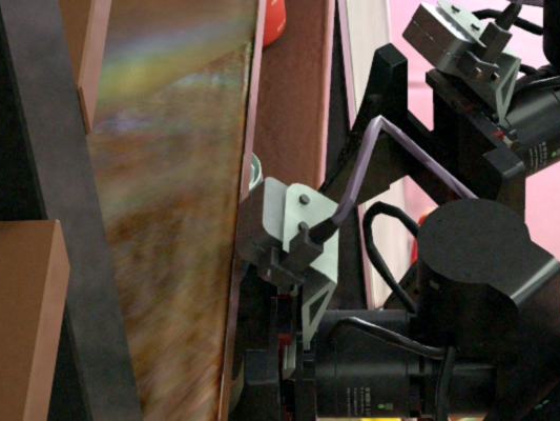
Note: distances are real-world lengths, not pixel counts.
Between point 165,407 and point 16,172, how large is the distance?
16.12 inches

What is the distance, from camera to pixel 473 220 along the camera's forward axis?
1196mm

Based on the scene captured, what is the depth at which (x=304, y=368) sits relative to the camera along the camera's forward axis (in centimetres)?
121.3

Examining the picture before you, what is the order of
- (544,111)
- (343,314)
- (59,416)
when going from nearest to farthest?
(59,416), (343,314), (544,111)

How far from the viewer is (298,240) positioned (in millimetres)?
1177

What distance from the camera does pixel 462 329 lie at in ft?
3.921

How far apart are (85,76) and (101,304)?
0.088 m

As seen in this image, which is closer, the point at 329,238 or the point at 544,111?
the point at 329,238

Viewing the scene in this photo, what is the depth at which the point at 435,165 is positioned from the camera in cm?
130.9

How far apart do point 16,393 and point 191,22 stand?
661 mm

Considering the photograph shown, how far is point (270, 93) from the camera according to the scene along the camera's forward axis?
6.001 ft

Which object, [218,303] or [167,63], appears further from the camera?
[167,63]

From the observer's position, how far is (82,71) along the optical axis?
0.828m

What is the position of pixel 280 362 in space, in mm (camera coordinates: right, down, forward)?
(0, 78, 1223)

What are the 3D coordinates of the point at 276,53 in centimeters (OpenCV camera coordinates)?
(-0.2, -12.2, 186.1)

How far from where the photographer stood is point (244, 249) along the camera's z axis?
1.196 meters

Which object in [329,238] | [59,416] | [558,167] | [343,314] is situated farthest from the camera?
[558,167]

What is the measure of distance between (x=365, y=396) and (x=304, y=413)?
33 mm

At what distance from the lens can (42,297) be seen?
0.752 metres

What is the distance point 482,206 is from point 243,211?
0.121 metres

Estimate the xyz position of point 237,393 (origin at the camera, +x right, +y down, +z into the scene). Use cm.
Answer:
(-2.1, 9.2, 120.7)

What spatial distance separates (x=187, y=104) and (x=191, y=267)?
0.125 metres

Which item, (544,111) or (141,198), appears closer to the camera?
(141,198)
